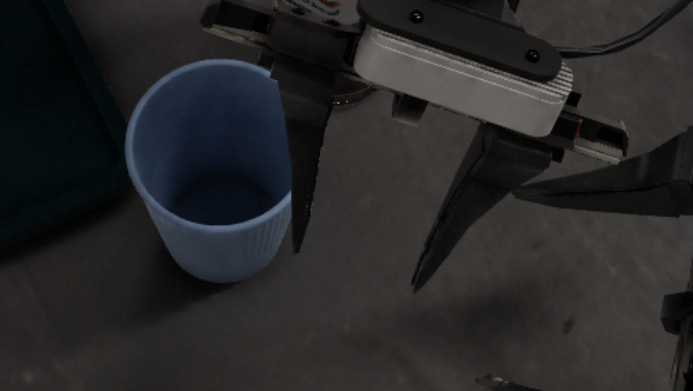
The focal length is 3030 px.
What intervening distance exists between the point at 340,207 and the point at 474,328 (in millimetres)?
87

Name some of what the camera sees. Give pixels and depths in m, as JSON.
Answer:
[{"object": "blue cup", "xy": [200, 123], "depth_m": 1.407}]

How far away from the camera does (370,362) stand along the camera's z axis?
142.6cm

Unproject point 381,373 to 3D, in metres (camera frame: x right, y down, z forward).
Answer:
(0.017, 0.084, 1.424)

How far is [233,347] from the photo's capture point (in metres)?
1.428

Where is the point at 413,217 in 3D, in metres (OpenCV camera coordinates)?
(0.032, 0.011, 1.452)

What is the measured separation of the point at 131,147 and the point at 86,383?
13.5 centimetres

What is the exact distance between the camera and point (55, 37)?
1.476 m

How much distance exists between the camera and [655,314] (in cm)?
143.7

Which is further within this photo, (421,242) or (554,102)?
(421,242)

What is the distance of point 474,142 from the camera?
3.931 feet

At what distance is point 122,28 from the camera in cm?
148.4

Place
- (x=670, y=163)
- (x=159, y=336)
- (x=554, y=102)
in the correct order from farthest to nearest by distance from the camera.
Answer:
1. (x=159, y=336)
2. (x=670, y=163)
3. (x=554, y=102)

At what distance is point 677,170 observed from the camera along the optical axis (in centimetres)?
128.2

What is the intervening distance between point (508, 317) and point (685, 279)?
87mm

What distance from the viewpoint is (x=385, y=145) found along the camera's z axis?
1.465 meters

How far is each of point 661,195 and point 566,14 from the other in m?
0.212

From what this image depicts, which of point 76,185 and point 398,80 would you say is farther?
point 76,185
